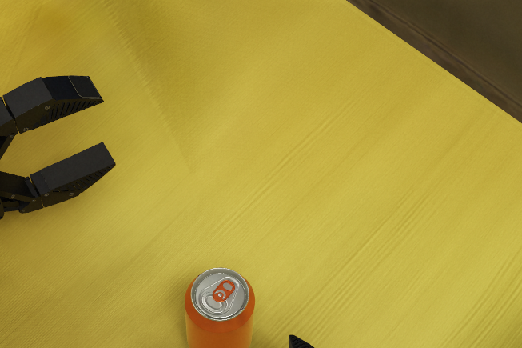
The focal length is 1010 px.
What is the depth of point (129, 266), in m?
1.07
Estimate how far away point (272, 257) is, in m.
1.10
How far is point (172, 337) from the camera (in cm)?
104.2
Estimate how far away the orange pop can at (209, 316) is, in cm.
93.7
